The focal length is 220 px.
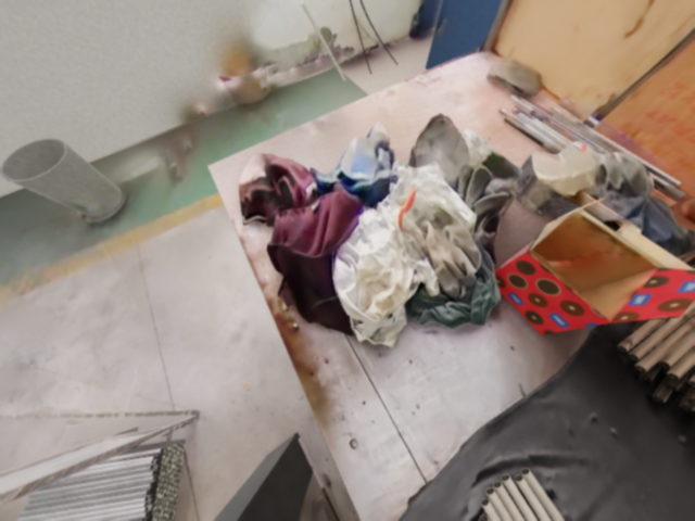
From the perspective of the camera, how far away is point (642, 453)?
1.070ft

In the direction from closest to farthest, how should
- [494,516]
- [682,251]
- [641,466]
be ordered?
[494,516], [641,466], [682,251]

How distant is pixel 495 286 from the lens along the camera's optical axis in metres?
0.402

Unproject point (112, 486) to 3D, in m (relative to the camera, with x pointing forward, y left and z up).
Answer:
(0.636, 0.689, -0.664)

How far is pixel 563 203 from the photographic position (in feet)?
1.530

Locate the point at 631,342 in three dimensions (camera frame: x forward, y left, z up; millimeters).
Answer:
(355, -465, -134)

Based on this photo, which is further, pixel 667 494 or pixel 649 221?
pixel 649 221

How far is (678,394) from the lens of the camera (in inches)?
13.98

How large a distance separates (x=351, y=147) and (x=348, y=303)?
326mm

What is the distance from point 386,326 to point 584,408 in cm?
34.0

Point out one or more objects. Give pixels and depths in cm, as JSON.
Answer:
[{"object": "maroon cloth", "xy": [263, 194], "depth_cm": 49.1}, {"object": "beige rod", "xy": [556, 517], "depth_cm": 29.0}, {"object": "dark gloves", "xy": [489, 190], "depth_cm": 40.0}, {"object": "crumpled glove", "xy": [456, 254], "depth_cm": 37.2}, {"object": "red patterned cardboard box", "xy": [607, 283], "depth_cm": 38.2}]

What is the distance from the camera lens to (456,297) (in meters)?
0.388

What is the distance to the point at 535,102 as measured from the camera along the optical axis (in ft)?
2.103

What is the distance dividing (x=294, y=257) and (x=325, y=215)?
104 millimetres

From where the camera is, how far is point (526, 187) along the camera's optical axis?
0.503 m

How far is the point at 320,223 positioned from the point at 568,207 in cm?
52.6

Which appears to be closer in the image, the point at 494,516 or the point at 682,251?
the point at 494,516

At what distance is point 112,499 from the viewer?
622 mm
